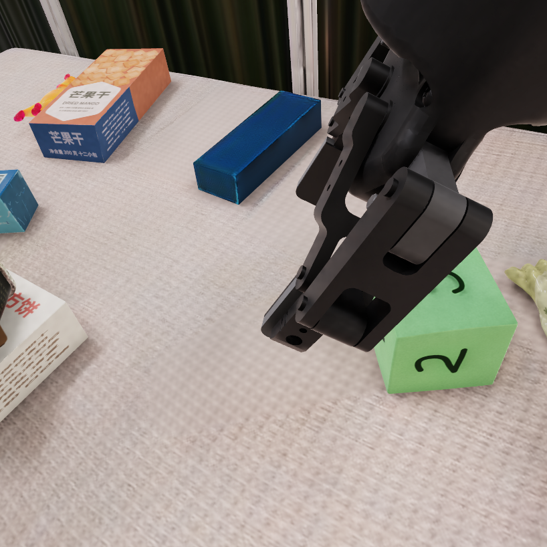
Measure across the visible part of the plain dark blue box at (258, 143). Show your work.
Actual span ≈ 6.5 cm
Opposite edges: (241, 122), (278, 167)
Apparent span = √((278 − 241)² + (167 − 122)²) = 58 px
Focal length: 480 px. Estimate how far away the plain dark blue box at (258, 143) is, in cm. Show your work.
Depth = focal length × actual span / apparent span = 480 × 6.5 / 58 = 53.8 cm
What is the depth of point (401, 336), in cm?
27.5
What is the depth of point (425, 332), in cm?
27.4
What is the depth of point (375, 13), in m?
0.131
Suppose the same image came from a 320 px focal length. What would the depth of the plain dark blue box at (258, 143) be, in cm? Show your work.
Depth = focal length × actual span / apparent span = 320 × 6.5 / 58 = 35.9 cm
